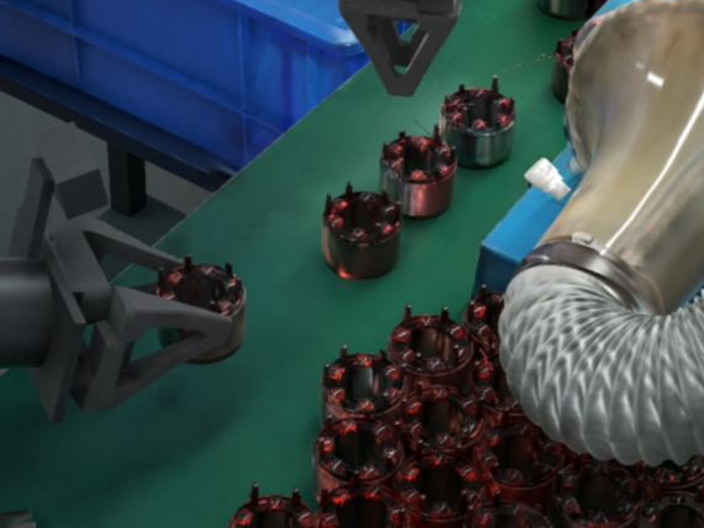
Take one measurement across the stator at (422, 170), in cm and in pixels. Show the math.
Actual span ≈ 4.9 cm
Edge pixels: (378, 167), (456, 173)
Span in pixels = √((456 - 378)² + (173 - 167)²) = 78 px
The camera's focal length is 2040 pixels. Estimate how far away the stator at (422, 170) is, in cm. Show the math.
Distance = focal length × actual span / span in pixels = 2040 × 4.9 / 78 = 128.2 cm
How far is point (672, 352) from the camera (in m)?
0.933
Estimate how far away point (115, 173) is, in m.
2.225
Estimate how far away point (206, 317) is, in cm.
107.2
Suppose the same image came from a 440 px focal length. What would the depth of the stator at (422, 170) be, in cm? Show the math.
Distance = focal length × actual span / span in pixels = 440 × 4.9 / 78 = 27.6 cm
